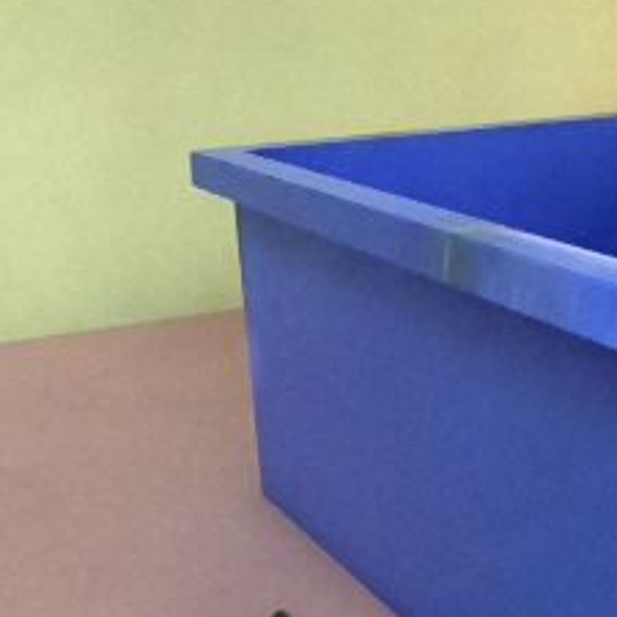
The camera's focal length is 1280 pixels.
Is the camera more than 300 mm away from the spot at (319, 226)?

Yep

Which is nearer to us in this shot, the spot at (525, 253) or the spot at (462, 297)?

That would be the spot at (525, 253).

Please report the distance between the lens and the spot at (371, 346).

Depth: 452 mm.

What distance is the spot at (492, 259) from the camera at?

That's 340 mm.

